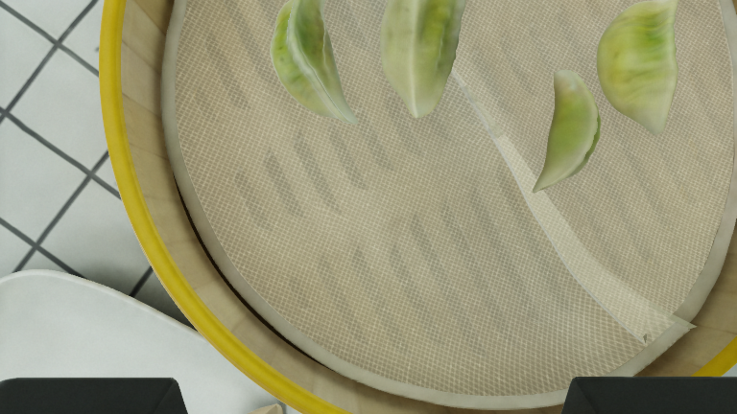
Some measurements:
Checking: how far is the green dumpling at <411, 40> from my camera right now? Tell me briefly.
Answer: The camera is separated from the green dumpling at <411, 40> by 179 mm.
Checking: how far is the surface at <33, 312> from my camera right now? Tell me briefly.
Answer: The camera is separated from the surface at <33, 312> by 199 mm.
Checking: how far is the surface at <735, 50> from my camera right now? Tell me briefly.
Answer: The camera is separated from the surface at <735, 50> by 209 mm.
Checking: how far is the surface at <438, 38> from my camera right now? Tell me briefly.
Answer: The camera is separated from the surface at <438, 38> by 187 mm.
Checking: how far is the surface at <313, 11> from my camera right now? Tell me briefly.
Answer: The camera is separated from the surface at <313, 11> by 182 mm.
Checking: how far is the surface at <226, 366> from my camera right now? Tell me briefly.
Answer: The camera is separated from the surface at <226, 366> by 206 mm.
